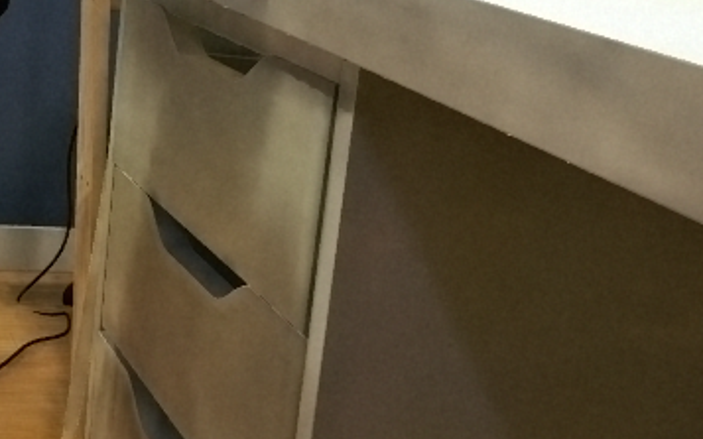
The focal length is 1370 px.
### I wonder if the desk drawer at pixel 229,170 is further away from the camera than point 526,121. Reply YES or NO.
YES

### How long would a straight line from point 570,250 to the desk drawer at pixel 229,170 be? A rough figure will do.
17 cm

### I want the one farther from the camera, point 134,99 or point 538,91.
point 134,99

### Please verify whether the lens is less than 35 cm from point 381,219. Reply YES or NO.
NO

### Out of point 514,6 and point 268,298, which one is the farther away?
point 268,298

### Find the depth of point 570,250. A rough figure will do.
58 cm

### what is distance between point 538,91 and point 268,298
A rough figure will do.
25 cm

